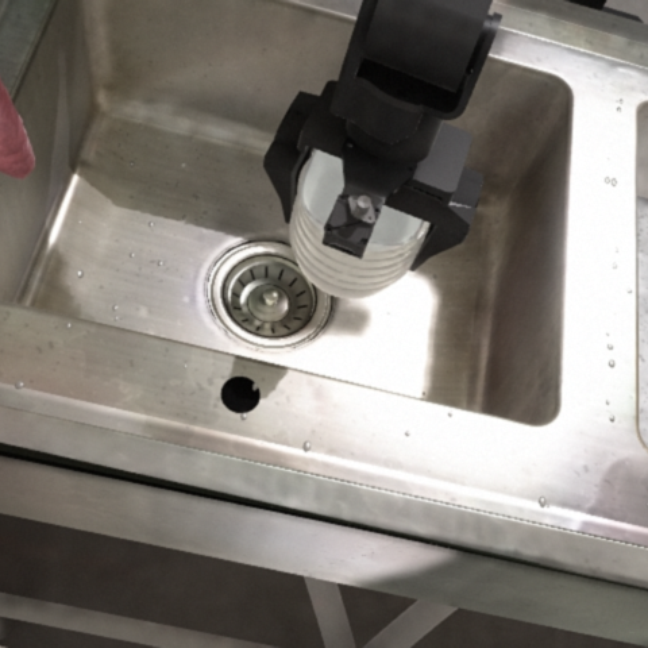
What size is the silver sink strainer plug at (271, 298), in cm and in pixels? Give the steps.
Physical span ≈ 7.8 cm
Endpoints: (225, 298), (312, 298)
Apparent span = 312 - 225 = 87 px
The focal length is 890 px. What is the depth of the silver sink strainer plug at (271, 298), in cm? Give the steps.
Depth = focal length × physical span / apparent span = 890 × 7.8 / 87 = 79.8 cm
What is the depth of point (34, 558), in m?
1.169
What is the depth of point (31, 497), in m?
0.428
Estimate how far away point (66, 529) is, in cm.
119.3
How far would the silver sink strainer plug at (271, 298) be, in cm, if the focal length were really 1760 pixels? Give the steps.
Depth = focal length × physical span / apparent span = 1760 × 7.8 / 87 = 157.8 cm
